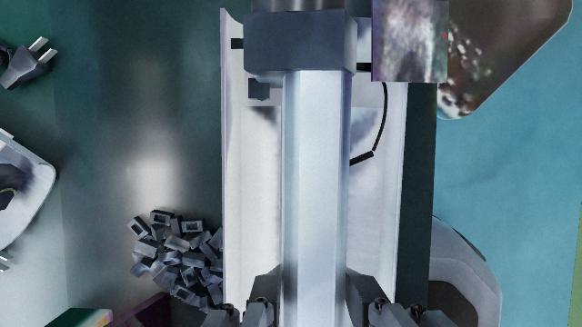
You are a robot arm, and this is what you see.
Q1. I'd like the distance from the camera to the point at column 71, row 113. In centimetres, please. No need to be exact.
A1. Approximately 26 cm

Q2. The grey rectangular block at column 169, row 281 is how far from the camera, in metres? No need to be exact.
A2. Approximately 0.25 m

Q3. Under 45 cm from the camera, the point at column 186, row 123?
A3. Yes

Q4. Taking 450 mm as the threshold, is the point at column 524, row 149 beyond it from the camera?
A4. Yes

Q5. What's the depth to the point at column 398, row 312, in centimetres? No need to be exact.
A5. Approximately 10 cm

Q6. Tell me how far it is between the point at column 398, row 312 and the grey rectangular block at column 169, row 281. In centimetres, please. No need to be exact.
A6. Approximately 22 cm

